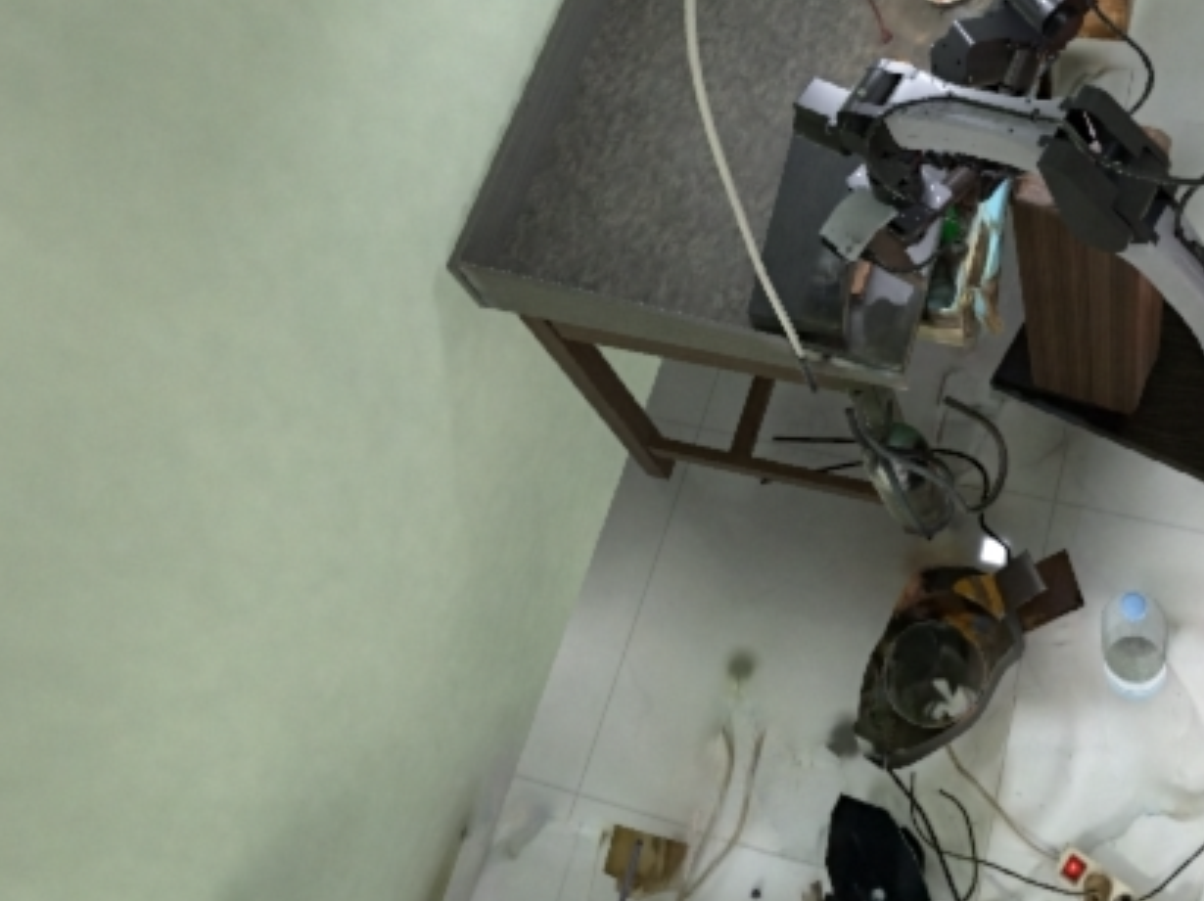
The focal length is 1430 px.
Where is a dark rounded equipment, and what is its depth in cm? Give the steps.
Pixel: (935, 614)
Edge pixels: (857, 742), (1030, 554)
Apparent size = √((1030 - 857)² + (742 - 554)²) = 255 px
Physical size ≈ 36.5 cm
Distance = focal length × physical size / apparent size = 1430 × 36.5 / 255 = 204.7 cm
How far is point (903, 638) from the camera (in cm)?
199.1
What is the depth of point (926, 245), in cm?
169.0
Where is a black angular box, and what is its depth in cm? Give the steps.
Pixel: (879, 881)
Edge pixels: (825, 868), (924, 878)
Apparent size = √((924 - 825)² + (878 - 868)²) = 100 px
Physical size ≈ 13.6 cm
Distance = focal length × physical size / apparent size = 1430 × 13.6 / 100 = 194.5 cm
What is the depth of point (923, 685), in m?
1.939
